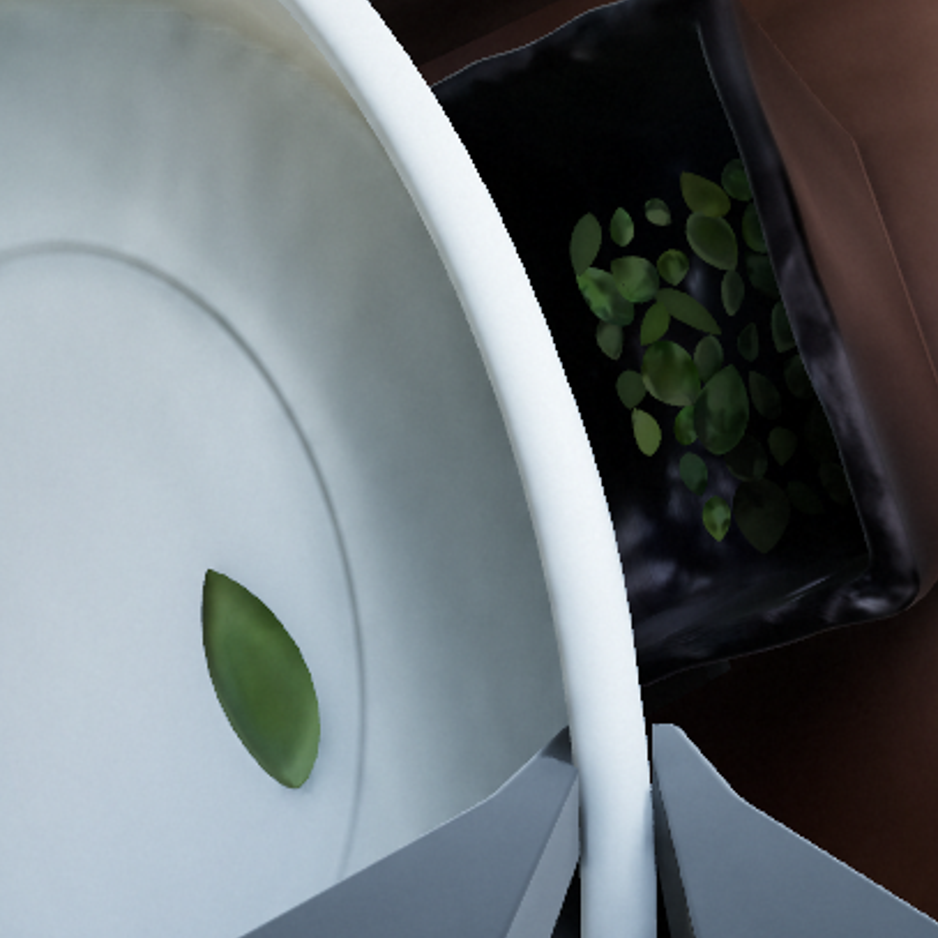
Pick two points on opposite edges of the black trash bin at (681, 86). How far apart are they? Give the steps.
True size ≈ 31.2 cm
Opposite edges: (604, 5), (823, 630)
Size in pixels = √((823 − 604)² + (630 − 5)²) = 662 px
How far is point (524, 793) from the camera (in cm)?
13.0
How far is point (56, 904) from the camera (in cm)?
24.6
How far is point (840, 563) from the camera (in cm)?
72.9
